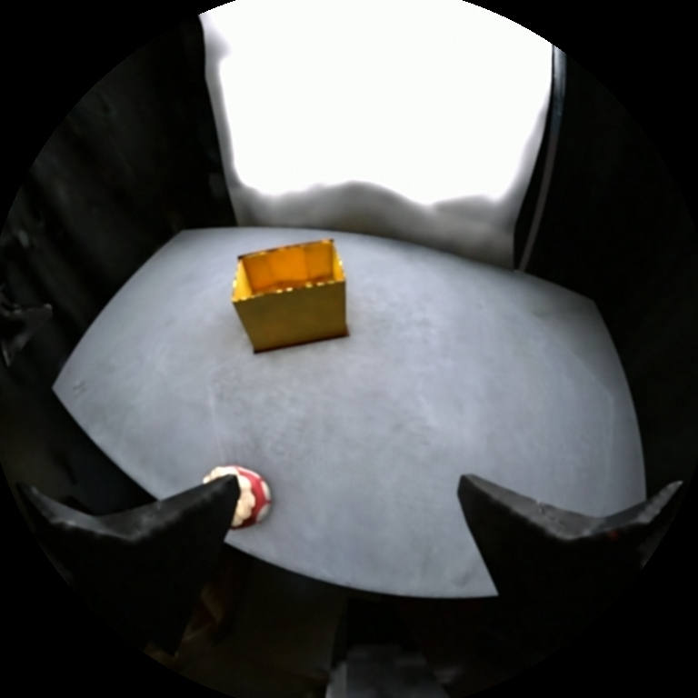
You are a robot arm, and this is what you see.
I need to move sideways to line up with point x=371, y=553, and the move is 0.02 metres to the right.
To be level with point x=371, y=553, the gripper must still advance 0.09 metres.
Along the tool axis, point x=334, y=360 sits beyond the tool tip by 0.25 metres.
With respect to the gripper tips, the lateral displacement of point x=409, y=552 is 0.06 metres to the right.
